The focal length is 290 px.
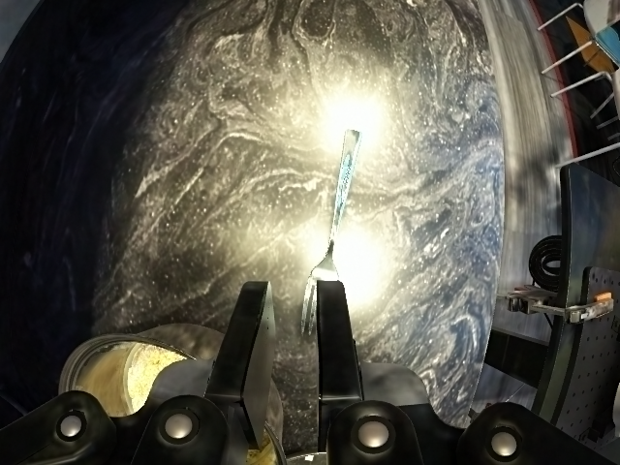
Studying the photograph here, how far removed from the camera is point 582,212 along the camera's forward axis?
25.8cm

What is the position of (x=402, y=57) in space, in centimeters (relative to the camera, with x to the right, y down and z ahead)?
(10.1, -19.1, 26.5)

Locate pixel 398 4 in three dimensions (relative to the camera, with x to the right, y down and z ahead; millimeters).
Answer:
(112, -289, 275)

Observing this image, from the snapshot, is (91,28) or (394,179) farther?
(91,28)

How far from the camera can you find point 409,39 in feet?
0.881

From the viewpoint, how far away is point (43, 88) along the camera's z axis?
0.237 meters

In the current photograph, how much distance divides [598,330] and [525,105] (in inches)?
60.64

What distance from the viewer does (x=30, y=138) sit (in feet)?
0.795

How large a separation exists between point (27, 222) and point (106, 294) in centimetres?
17.0

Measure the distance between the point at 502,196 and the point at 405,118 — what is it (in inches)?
5.05

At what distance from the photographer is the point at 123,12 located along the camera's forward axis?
27.4 cm

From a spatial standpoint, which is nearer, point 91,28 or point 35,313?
point 35,313

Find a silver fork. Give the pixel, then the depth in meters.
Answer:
(347,167), 0.249 meters

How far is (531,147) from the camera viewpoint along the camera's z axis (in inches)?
46.40

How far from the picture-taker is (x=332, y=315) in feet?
0.191

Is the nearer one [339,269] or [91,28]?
[339,269]

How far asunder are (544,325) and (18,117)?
1.906m

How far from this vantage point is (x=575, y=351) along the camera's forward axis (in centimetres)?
23.1
